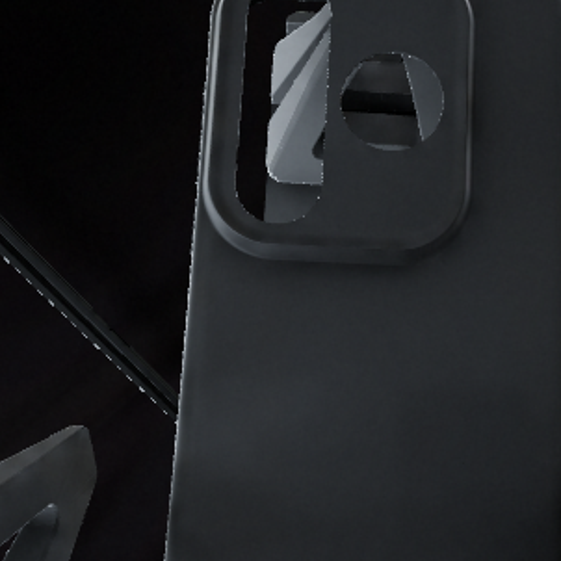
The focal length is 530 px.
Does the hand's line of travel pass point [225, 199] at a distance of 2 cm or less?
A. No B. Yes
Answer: A. No
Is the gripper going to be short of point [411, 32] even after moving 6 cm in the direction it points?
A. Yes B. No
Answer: B. No
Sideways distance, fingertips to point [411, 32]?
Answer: 0.015 m to the right
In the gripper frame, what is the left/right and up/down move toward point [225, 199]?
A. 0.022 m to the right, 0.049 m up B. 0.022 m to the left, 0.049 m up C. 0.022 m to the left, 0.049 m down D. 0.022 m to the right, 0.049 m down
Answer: B. 0.022 m to the left, 0.049 m up
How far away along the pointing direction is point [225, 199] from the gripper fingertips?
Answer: 0.020 m
